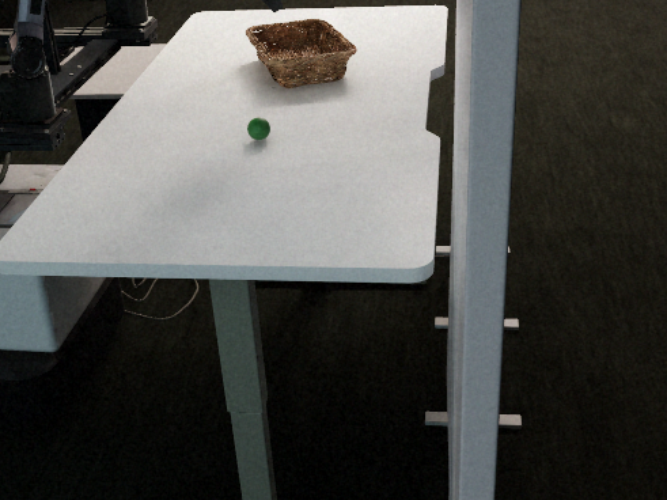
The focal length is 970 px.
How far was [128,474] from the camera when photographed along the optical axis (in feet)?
7.039

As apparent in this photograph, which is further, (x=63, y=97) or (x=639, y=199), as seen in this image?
(x=639, y=199)

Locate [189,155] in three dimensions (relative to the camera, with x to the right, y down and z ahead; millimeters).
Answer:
(-271, -178, 1814)

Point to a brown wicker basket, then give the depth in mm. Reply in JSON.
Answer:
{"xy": [338, 55], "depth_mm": 2078}

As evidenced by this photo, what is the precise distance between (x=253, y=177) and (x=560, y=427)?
99.8 cm

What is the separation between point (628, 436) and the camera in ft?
7.200

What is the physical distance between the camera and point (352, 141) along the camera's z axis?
1.831 m

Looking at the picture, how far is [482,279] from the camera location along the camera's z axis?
0.426m

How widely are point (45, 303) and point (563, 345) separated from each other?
1.299 m

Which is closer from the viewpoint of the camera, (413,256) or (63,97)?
(413,256)

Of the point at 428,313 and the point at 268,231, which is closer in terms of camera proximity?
the point at 268,231

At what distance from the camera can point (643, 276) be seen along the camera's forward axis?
2795 millimetres

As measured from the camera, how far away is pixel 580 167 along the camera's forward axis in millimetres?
3453

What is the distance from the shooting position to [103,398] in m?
2.396

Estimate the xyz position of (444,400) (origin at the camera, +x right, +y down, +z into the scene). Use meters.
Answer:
(0.268, 0.363, 2.337)

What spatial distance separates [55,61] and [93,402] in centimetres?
84.5

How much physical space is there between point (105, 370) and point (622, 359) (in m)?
1.325

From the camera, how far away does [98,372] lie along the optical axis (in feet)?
8.182
